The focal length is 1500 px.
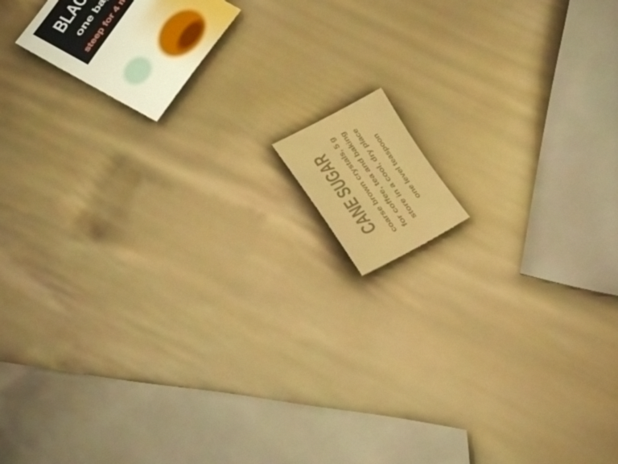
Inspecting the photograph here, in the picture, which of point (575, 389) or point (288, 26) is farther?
point (288, 26)

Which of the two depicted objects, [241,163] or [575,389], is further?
[241,163]

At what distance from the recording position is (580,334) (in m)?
0.505

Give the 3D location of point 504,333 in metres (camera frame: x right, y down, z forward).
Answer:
(0.066, 0.034, 0.506)

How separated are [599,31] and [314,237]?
129mm

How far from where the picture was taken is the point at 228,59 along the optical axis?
55.8cm

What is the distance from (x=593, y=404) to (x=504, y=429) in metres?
0.030

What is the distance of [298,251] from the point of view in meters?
0.524

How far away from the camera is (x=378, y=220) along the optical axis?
52.1 cm

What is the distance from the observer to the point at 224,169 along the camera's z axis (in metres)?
0.539

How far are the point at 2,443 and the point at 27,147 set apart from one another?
11.4cm

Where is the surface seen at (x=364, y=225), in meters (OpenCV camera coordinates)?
(0.019, -0.002, 0.521)

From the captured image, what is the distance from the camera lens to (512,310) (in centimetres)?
51.0

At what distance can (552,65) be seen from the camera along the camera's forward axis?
1.799 ft

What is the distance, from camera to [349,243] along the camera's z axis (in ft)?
1.702

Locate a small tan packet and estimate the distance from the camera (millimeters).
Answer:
[399,199], 524 millimeters

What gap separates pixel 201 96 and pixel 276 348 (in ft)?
0.338
